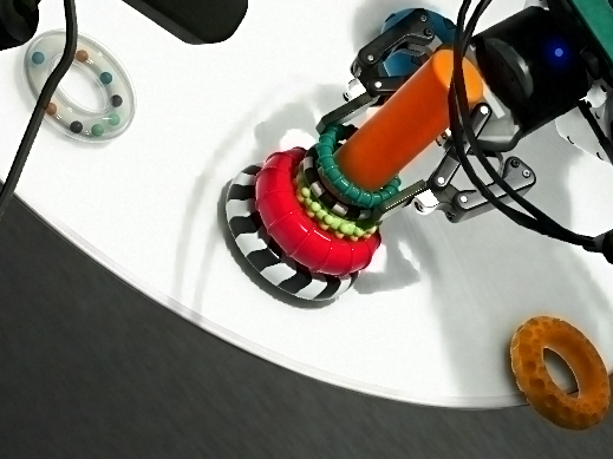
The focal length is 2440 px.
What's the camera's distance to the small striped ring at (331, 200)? roughly 1.57 m
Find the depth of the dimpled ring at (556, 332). roughly 1.74 m
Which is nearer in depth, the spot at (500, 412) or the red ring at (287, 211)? the red ring at (287, 211)
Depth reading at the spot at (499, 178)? roughly 1.31 m
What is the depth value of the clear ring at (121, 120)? roughly 1.57 m
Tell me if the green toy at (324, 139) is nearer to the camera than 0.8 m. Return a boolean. false
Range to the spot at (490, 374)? roughly 1.70 m
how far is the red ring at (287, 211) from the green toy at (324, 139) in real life roughly 0.05 m
